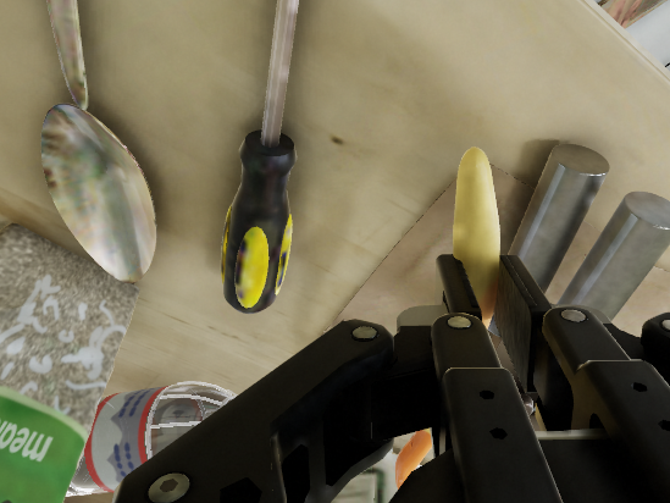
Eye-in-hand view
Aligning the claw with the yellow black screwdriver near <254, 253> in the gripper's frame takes 3.0 inches to the left and 0.5 inches down.
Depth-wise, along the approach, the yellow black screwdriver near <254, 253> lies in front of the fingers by 2.2 inches.
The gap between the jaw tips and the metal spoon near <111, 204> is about 6.4 inches.
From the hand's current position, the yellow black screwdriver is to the left.
